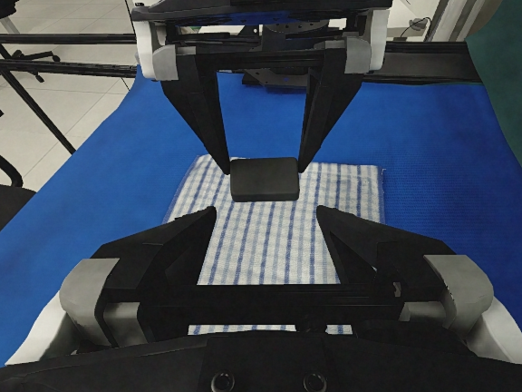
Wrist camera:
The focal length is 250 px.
- In gripper terms, how much left/right and up/down until the tool tip points at the black rectangular box, in m? Use a full sentence.
- In the wrist camera view, aligning the jaws with the black rectangular box takes a move of 0.001 m to the right and 0.008 m up.
- how far forward along the approach axis is the black rectangular box relative to the finger tips
Measure in m. Use a full sentence.
- The forward distance from the fingertips along the gripper's axis to the black rectangular box is 0.043 m.
- Find: distance between gripper tips and pixel (x=303, y=8). Measure in m. Tell me briefly.
- The distance separating pixel (x=303, y=8) from the fingertips is 0.115 m.
- How much distance separates the camera from pixel (x=242, y=186), in m? Use a full sentence.
- In this image, the depth of pixel (x=242, y=186) is roughly 0.192 m.
- Tell me which way, left or right, the TCP should go for pixel (x=242, y=186). Use a full sentence.
- Compared with the jaws, pixel (x=242, y=186) is off to the left.
- How far is pixel (x=270, y=2) from the end of the gripper fingers, in m? Tell me briefly.
- Distance from the fingertips to pixel (x=270, y=2): 0.116 m.
